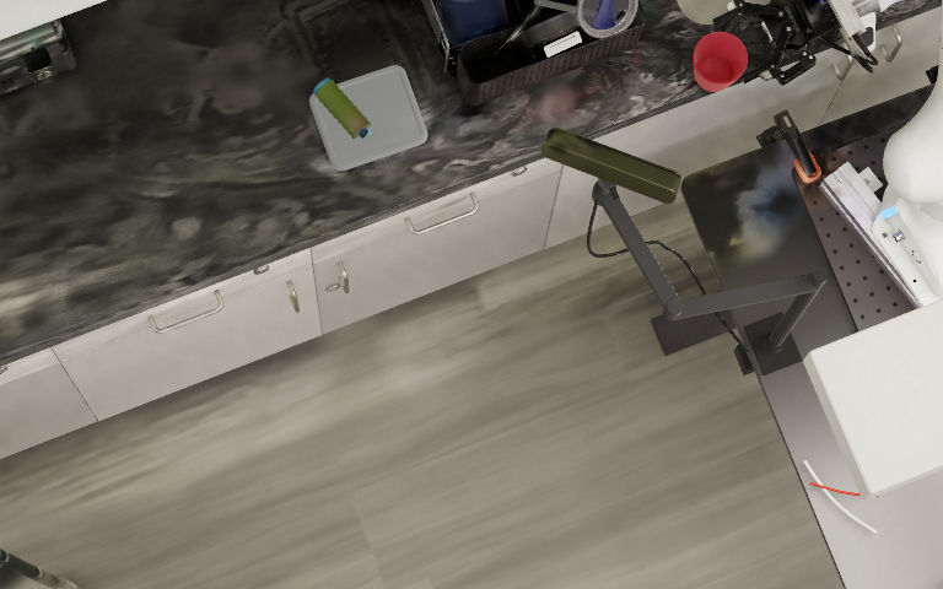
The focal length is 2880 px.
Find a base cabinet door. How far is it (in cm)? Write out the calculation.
Location: (171, 371)
Opposite edges: (79, 391), (316, 300)
Size in the image = √((316 − 79)² + (391 − 300)²) = 254 px
True size ≈ 39.5 cm
Distance from the camera = focal length × true size / size in the image = 2880 × 39.5 / 254 = 447.9 cm
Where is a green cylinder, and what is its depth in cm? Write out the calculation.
Location: (334, 100)
Opposite edges: (318, 83), (367, 136)
Size in the image = √((367 − 318)² + (136 − 83)²) = 72 px
True size ≈ 10.1 cm
Distance from the camera = focal length × true size / size in the image = 2880 × 10.1 / 72 = 404.0 cm
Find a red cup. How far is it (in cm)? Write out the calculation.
Location: (711, 63)
Opposite edges: (720, 31), (720, 90)
Size in the image = 90 − 31 = 59 px
True size ≈ 8.3 cm
Distance from the camera = focal length × true size / size in the image = 2880 × 8.3 / 59 = 405.2 cm
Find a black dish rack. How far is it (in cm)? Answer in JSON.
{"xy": [450, 53], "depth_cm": 405.3}
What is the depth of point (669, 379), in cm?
492.3
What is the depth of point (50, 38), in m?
3.94
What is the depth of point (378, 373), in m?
4.91
